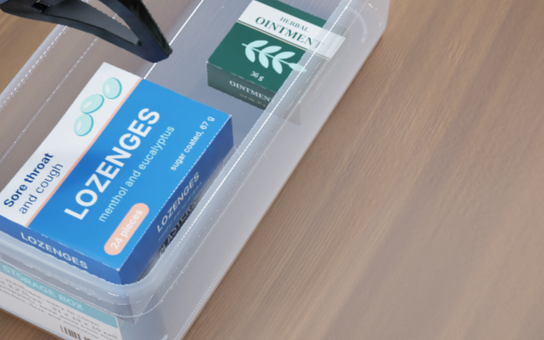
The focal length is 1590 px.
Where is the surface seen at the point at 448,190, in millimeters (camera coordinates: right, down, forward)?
(100, 12, 909)

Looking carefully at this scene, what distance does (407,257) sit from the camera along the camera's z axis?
883mm

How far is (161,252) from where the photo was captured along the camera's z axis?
0.830m

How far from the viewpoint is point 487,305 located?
86.5cm

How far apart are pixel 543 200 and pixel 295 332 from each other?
16.5 centimetres

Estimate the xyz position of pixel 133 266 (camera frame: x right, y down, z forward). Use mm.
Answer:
(-69, 48, 791)

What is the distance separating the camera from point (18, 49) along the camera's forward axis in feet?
3.197

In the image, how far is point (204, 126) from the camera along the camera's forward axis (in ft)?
2.713

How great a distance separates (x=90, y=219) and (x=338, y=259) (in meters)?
0.157

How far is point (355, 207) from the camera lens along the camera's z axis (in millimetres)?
903

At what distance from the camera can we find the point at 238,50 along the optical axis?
3.083ft

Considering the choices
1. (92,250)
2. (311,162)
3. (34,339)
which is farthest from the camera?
(311,162)

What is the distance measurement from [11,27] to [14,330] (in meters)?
0.218

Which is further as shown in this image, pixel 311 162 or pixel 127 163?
pixel 311 162

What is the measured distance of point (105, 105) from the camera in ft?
2.749

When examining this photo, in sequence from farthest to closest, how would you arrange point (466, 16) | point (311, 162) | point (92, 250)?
1. point (466, 16)
2. point (311, 162)
3. point (92, 250)

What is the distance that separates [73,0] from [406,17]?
27.3cm

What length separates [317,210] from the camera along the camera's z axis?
0.902m

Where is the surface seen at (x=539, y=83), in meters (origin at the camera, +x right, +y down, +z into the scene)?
(0.160, -0.051, 0.955)

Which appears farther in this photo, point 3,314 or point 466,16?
point 466,16

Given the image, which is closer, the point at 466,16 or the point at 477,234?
the point at 477,234

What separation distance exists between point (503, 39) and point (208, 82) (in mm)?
184

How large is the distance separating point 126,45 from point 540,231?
0.265 m
